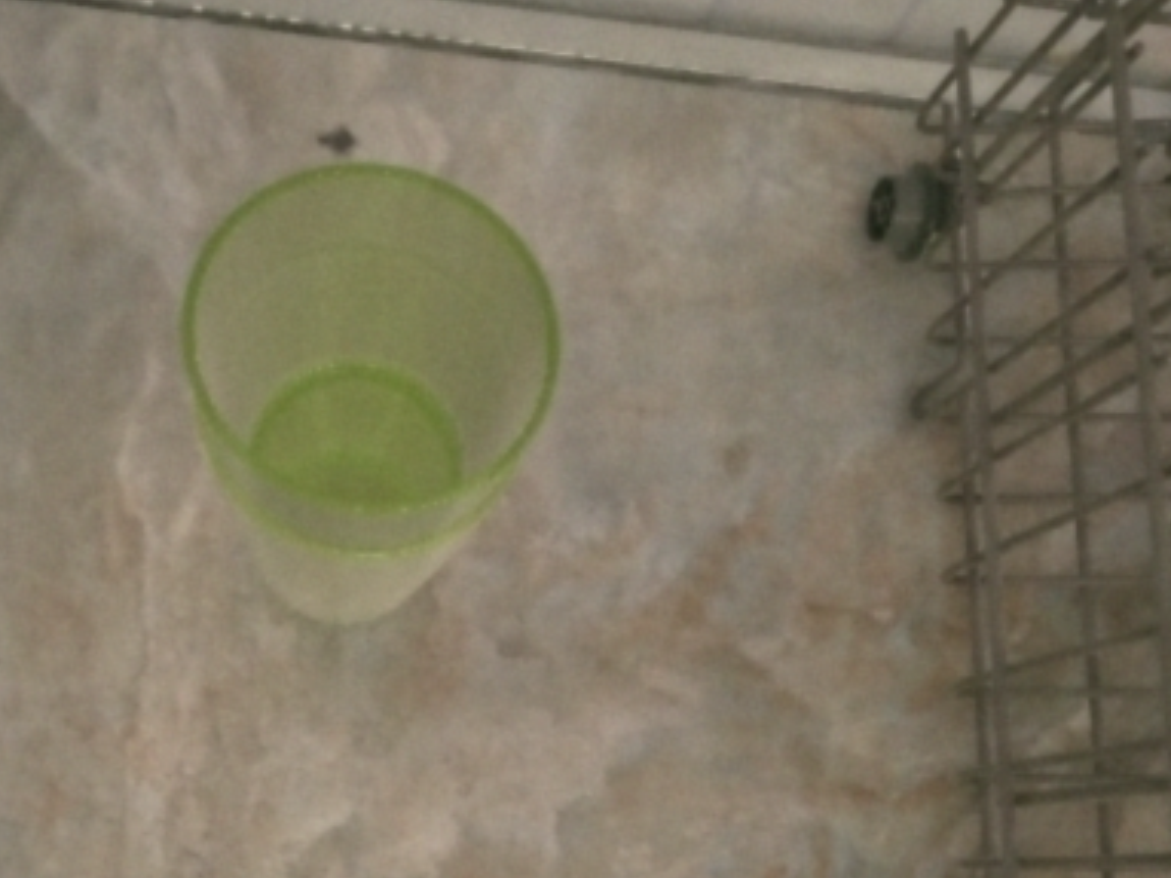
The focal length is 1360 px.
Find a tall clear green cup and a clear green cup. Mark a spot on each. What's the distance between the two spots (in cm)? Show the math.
Tall clear green cup: at (291, 561), depth ≈ 35.3 cm
Clear green cup: at (307, 316), depth ≈ 36.1 cm
Offset in the image plane ≈ 6.5 cm
Depth offset = 36.1 - 35.3 = 0.8 cm
Distance = √(offset in the image plane² + depth offset²) = √(6.5² + 0.8²) = 6.5 cm
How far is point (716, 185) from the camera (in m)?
0.525
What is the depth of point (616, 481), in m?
0.493
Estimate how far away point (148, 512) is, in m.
0.461
